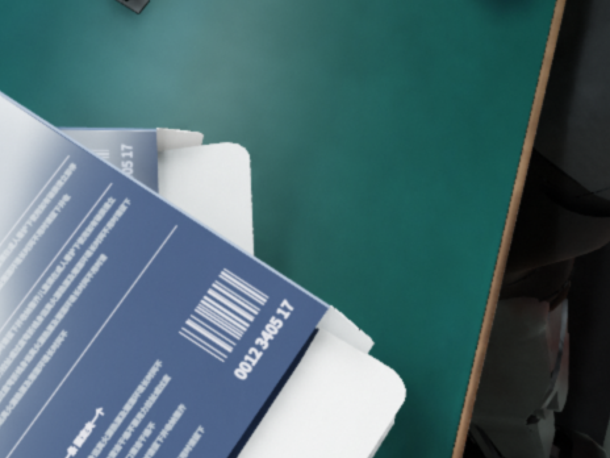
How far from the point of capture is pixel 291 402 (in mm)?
453

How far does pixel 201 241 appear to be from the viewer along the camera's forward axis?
0.45 m

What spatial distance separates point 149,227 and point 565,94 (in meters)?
0.38

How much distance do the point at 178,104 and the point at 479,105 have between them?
10.7 cm

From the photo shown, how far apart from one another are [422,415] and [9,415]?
210 millimetres

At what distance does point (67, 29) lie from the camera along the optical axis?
64.5cm

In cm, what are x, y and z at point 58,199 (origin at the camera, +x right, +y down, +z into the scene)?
(-6.1, -0.7, 44.6)

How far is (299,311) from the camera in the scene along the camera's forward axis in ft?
1.46

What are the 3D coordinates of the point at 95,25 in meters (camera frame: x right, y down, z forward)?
(-0.075, -0.073, 0.647)

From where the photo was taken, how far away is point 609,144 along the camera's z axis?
79.2cm

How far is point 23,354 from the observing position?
429mm

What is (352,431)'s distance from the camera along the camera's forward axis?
1.475 ft

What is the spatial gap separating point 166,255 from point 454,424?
7.32 inches

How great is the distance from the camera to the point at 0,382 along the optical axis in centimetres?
42.5

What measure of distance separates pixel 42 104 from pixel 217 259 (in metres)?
0.20

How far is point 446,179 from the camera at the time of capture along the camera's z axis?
637 millimetres

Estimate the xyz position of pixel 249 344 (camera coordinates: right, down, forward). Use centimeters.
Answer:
(-1.4, 2.8, 44.0)
